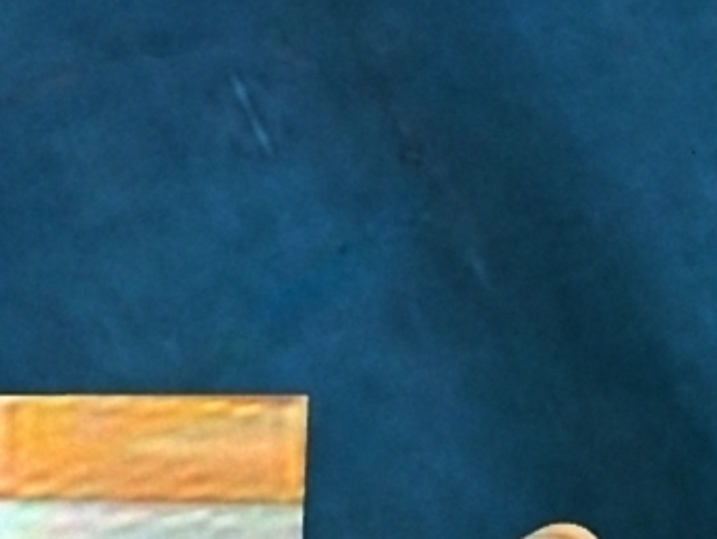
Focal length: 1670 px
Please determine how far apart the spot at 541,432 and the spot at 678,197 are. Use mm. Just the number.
83
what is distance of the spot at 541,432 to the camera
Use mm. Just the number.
448
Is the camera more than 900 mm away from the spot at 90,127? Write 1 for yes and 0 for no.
0
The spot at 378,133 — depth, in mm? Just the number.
480
